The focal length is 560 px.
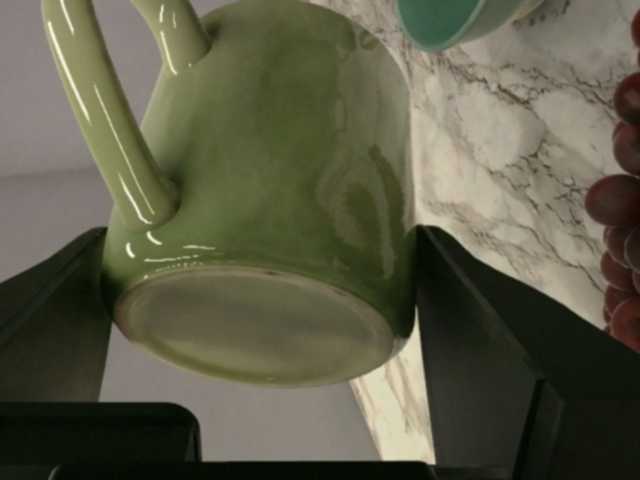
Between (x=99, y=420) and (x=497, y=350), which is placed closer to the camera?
(x=99, y=420)

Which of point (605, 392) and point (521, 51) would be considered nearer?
point (605, 392)

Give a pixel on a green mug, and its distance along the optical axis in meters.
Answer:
[267,178], 0.120 meters

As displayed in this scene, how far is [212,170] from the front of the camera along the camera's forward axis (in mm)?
123

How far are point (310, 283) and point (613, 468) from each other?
6.1 cm

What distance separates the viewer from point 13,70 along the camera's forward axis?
2.180 feet

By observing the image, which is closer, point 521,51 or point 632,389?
point 632,389

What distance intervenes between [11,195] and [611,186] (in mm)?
748

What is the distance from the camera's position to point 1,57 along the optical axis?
64.8 centimetres

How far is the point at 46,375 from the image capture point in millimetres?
110

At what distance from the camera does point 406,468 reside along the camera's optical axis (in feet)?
0.23

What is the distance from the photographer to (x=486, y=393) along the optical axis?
0.11 meters

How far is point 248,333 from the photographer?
5.87 inches

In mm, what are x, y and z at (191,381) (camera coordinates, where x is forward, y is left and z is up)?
(620, 143, -158)

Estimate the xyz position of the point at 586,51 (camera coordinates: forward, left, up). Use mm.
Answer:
(286, -130, 92)

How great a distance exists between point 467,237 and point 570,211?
0.310ft

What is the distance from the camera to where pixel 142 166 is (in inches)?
4.62

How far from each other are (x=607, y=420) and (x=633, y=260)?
146mm
